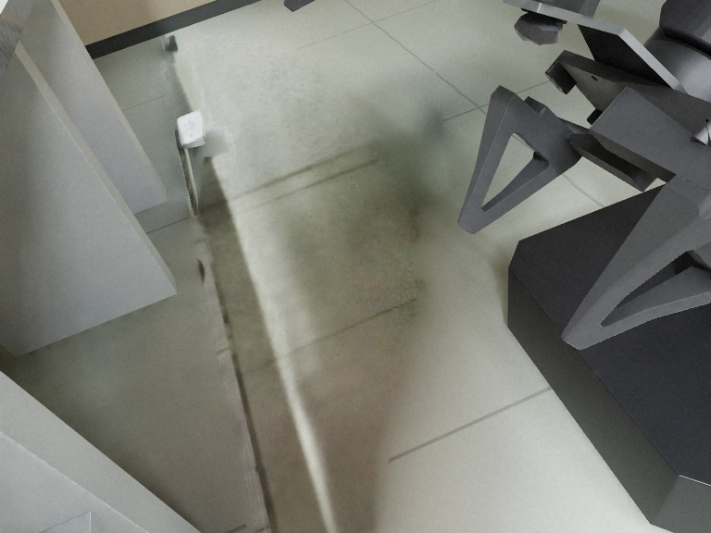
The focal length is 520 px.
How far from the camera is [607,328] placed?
220mm

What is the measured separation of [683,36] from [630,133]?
4.4cm

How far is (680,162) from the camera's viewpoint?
186 millimetres

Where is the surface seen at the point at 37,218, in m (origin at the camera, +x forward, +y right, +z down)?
(1.312, -0.808, -0.121)

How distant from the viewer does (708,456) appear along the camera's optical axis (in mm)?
767

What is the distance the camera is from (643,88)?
211 millimetres

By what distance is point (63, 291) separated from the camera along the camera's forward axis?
1469 mm

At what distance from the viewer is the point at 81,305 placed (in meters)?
1.52

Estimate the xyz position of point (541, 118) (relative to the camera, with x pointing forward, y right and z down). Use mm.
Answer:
(282, 101, -81)

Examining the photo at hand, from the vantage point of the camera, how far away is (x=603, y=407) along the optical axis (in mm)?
912

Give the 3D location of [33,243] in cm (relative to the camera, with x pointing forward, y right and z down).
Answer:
(135.1, -84.2, -5.9)

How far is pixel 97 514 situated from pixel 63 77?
1.40m

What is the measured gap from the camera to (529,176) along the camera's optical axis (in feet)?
1.00

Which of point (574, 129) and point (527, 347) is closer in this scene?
point (574, 129)

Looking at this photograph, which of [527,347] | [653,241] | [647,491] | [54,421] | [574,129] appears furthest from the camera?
[527,347]

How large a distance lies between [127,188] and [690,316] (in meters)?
1.79

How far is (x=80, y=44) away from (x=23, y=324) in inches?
34.43

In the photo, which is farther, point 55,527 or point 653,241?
point 55,527

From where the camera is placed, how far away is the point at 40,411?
66.5 centimetres

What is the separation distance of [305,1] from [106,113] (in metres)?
1.37

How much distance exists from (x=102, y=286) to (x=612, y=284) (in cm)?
154.9

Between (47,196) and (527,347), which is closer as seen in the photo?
(527,347)

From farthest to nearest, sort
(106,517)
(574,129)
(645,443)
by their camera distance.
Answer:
(645,443), (106,517), (574,129)
